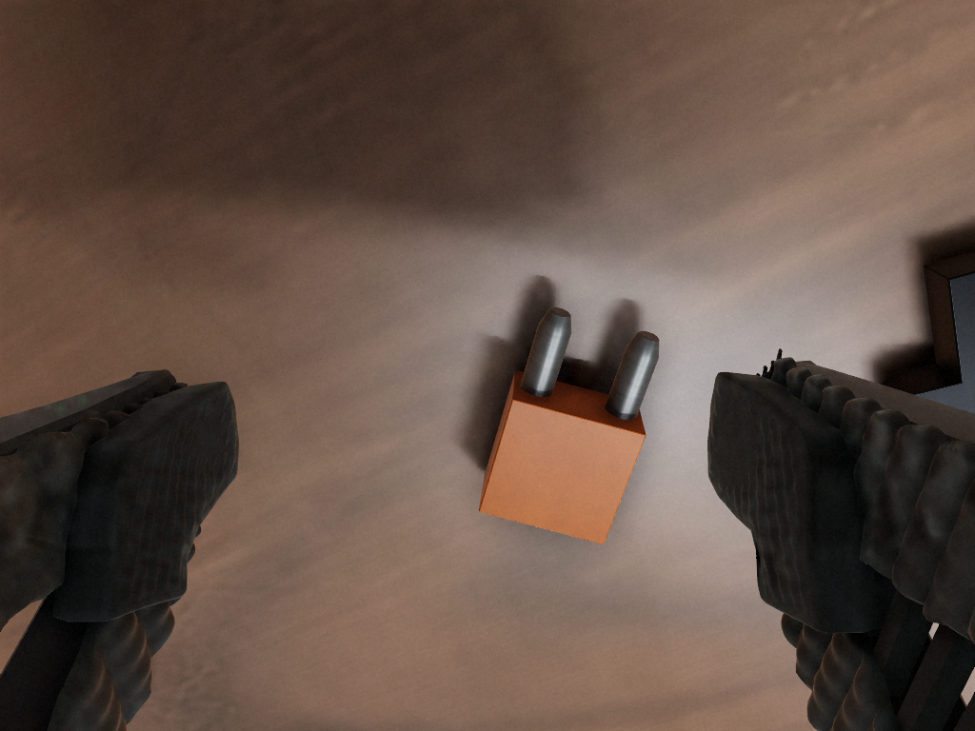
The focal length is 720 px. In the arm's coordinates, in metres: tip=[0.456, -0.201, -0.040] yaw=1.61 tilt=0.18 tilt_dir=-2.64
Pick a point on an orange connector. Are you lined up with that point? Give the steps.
Orange connector: pixel (530, 467)
Going straight down, the gripper lands at: (499, 302)
Error right in the picture ~ 0.006 m
Error up in the picture ~ -0.023 m
Picture right, in the arm's axes = (cos(yaw), sin(yaw)) = (cos(1.61), sin(1.61)) = (-0.039, 0.999)
Picture up, in the arm's axes = (-sin(yaw), cos(yaw)) = (-0.999, -0.039)
Move = error right * picture right + error up * picture up = 0.006 * (-0.039, 0.999) + (-0.023) * (-0.999, -0.039) = (0.023, 0.007) m
New position = tip + move = (0.456, -0.201) + (0.023, 0.007) = (0.479, -0.194) m
Length of the move = sqrt(0.023**2 + 0.007**2) = 0.024 m
Lined up (within 0.02 m)? 0.024 >= 0.02, so no
